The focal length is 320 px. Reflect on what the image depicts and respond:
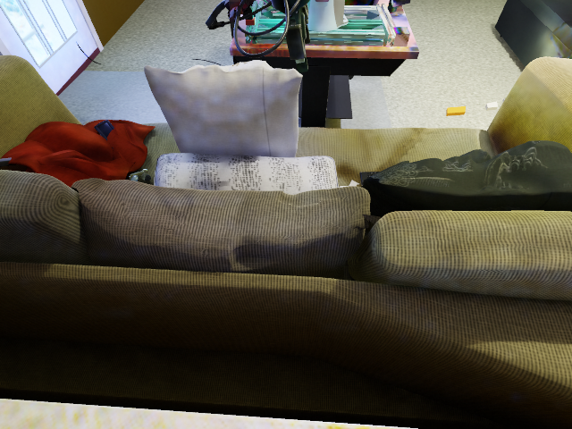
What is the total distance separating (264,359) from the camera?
888mm

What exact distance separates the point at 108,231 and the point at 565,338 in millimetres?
750

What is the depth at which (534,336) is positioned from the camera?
0.497m

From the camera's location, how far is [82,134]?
1.097 metres

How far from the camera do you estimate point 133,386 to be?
2.796 feet

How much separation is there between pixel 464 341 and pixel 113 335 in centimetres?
81.1

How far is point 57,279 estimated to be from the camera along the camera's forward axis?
1.903ft

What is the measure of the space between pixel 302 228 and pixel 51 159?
2.817 feet

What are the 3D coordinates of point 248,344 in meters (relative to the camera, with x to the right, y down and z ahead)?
(-0.097, 0.334, 0.830)

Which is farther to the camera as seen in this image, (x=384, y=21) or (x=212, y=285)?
(x=384, y=21)

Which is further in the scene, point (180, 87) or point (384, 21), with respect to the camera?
point (384, 21)

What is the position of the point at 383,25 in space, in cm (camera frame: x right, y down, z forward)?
(33.9, -65.5, 112.1)

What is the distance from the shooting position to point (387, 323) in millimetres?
542

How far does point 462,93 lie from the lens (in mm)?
2155

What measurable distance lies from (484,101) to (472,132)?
3.604 feet

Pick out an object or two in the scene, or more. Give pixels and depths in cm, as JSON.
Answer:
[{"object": "white pillow", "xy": [254, 124], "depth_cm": 90.1}]

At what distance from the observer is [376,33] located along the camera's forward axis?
1.073 metres

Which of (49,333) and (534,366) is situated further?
(49,333)
